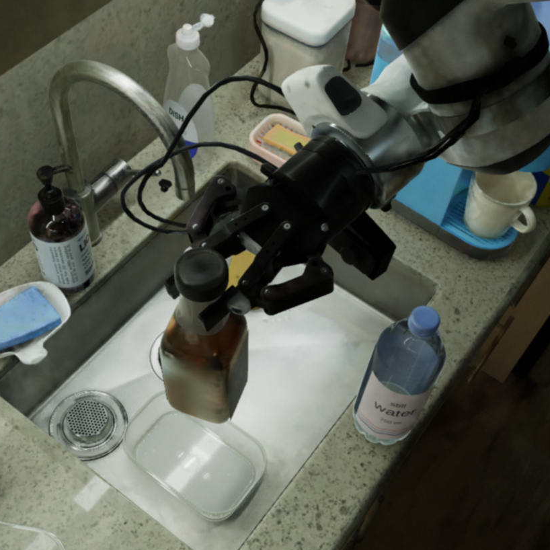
* **the surface at (71, 284) depth from viewpoint:** 109 centimeters
* **estimated depth of the surface at (289, 133):** 127 centimeters
* **Euclidean distance the water bottle located at (410, 360) to the blue sponge located at (21, 314):** 52 centimeters
* **distance from the clear container located at (212, 462) to the surface at (97, 391):** 21 centimeters
* **the water bottle located at (410, 360) or the blue sponge located at (21, 314) in front:** The water bottle
* **the surface at (224, 245) z-depth:** 63 centimeters
* **farther object (the surface at (438, 546) | the clear container located at (212, 462)):** The surface at (438, 546)
* **Euclidean distance the surface at (289, 133) to the surface at (224, 245):** 67 centimeters
